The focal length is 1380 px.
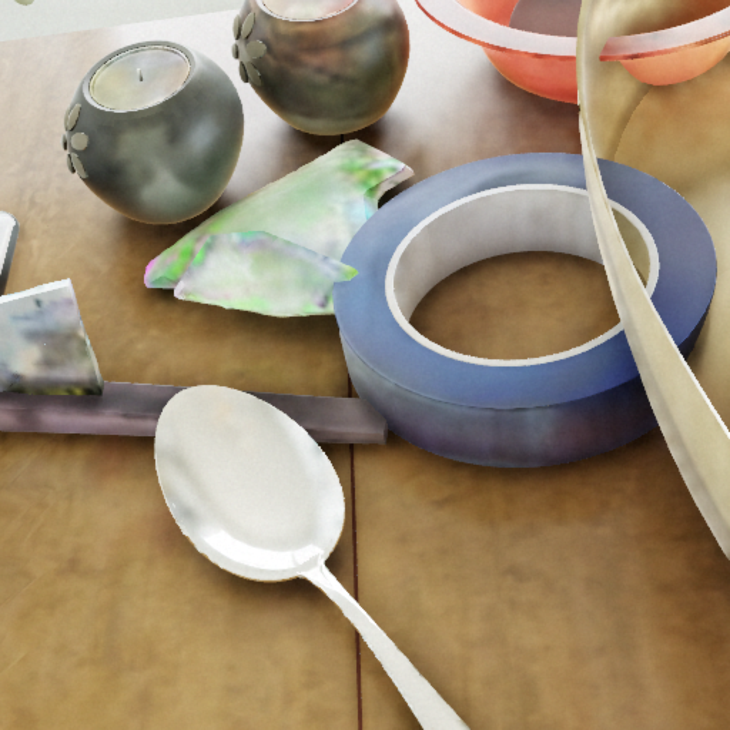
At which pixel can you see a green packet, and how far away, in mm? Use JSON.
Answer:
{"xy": [237, 267], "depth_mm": 433}

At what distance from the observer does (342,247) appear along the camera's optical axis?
45.1 centimetres

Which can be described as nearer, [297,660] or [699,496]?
[699,496]

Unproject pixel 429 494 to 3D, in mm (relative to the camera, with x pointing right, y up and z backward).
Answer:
(19, -37, -396)

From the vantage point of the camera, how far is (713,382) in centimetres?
37.7

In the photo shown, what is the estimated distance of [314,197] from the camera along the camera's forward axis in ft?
1.548

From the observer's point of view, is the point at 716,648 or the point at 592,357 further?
the point at 592,357

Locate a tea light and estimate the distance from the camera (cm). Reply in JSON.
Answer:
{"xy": [123, 77], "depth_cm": 47.7}

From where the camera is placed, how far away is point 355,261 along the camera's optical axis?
43.0 centimetres

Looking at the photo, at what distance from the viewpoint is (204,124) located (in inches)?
18.27

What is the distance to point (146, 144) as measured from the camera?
45.9 centimetres

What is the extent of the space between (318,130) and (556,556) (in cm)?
20.6

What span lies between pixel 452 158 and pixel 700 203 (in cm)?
9.9

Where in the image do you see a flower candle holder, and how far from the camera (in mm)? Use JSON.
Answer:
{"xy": [167, 173], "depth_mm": 464}

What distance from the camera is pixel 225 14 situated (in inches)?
23.43

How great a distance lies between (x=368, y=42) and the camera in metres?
0.487

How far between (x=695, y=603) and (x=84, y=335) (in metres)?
0.192

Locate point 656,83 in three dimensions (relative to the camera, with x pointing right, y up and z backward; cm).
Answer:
(10.5, 10.1, -49.4)

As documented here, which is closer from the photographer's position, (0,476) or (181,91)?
(0,476)

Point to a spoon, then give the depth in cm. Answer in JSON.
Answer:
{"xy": [230, 494], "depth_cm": 39.9}

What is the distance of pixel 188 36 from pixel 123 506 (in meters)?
0.255

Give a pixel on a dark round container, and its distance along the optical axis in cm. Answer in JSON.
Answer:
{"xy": [365, 46], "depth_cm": 48.6}
